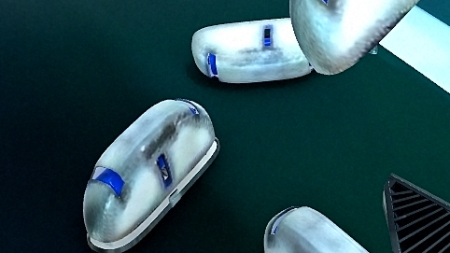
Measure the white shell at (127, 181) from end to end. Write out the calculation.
Physical span ≈ 9.0 cm
Edges: (85, 227), (199, 105)
Span in pixels = √((199 - 85)² + (227 - 105)²) = 167 px
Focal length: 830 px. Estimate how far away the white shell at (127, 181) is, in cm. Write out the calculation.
Distance from the camera = focal length × physical span / span in pixels = 830 × 9.0 / 167 = 44.7 cm
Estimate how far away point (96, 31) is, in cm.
62.1
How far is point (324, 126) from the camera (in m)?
0.50
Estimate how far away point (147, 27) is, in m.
0.62
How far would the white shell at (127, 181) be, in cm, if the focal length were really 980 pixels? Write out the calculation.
Distance from the camera = focal length × physical span / span in pixels = 980 × 9.0 / 167 = 52.8 cm
